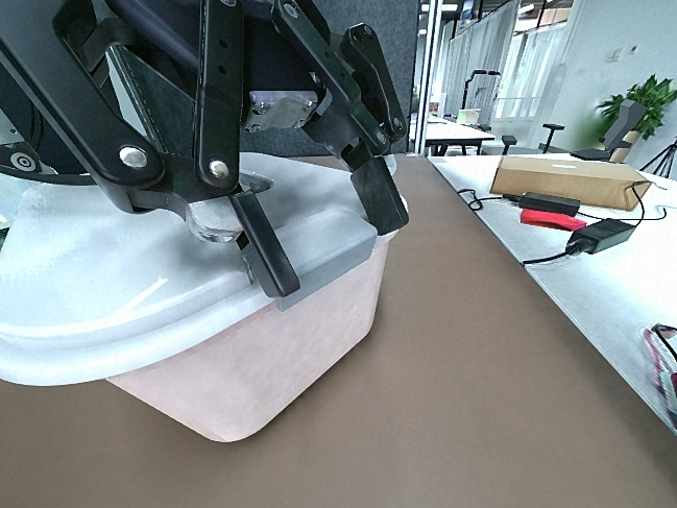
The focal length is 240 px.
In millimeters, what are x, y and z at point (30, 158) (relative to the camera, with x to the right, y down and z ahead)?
(-631, -191, 581)

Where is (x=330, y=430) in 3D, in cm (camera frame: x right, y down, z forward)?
(-0.4, 14.6, 18.6)

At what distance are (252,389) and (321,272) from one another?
0.094 meters

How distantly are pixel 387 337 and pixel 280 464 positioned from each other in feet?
0.478

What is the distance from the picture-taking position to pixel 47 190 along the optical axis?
241 millimetres

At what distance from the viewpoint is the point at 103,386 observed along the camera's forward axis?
0.245 m

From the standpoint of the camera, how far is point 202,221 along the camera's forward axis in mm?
77

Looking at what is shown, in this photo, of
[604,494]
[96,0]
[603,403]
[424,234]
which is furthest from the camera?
[424,234]

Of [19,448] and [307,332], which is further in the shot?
[19,448]

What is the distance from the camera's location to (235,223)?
0.082m

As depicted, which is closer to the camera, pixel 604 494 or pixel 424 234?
pixel 604 494

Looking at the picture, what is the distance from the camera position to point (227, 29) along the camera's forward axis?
0.085 meters

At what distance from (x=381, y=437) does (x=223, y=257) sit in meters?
0.180

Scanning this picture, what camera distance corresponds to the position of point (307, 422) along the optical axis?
0.632 ft

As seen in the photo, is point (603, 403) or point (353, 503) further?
point (603, 403)

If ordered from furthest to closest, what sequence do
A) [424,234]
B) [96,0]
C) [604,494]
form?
[424,234]
[604,494]
[96,0]

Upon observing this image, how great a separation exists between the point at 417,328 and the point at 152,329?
0.243 metres

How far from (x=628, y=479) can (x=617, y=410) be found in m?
0.054

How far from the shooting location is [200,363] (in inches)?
4.50

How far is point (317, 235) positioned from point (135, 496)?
22.6 cm

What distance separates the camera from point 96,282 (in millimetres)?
106

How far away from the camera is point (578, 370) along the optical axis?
0.654 ft

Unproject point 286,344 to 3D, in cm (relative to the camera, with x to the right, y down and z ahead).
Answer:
(-3.1, 6.0, 15.3)
